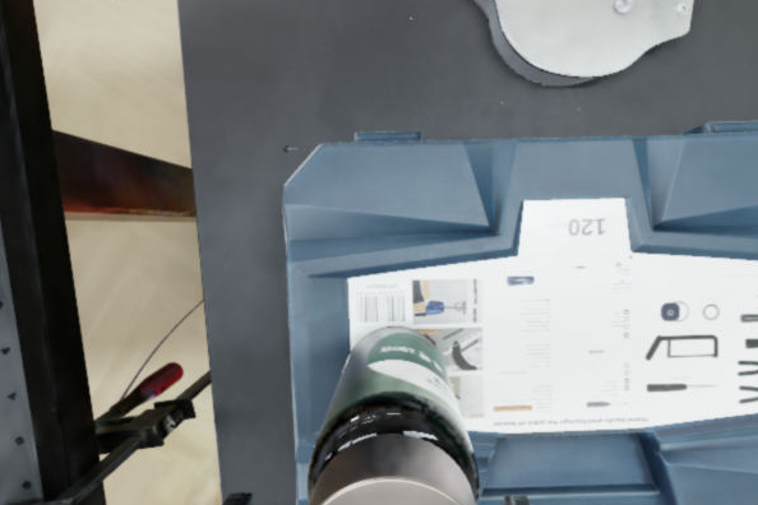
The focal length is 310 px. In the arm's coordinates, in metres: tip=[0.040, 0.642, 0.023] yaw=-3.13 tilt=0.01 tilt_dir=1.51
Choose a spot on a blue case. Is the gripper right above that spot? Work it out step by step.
Blue case: pixel (632, 358)
Going straight down, the gripper lands at: (387, 367)
Gap right in the image ≈ 0.158 m
Gap up in the image ≈ 0.004 m
Image right, in the arm's axes = (cos(yaw), sin(yaw)) = (cos(-3.13), sin(-3.13)) = (-1.000, -0.012)
Image up, in the arm's axes = (-sin(yaw), cos(yaw)) = (0.012, -1.000)
Move = gap right × image right + gap up × image up = 0.158 × (-1.000, -0.012) + 0.004 × (0.012, -1.000) = (-0.158, -0.006) m
Target = tip + move = (0.040, 0.642) + (-0.158, -0.006) = (-0.118, 0.636) m
Distance to move = √((-0.158)² + (-0.006)²) = 0.158 m
Lined up (within 0.02 m)? 0.158 ≥ 0.02, so no
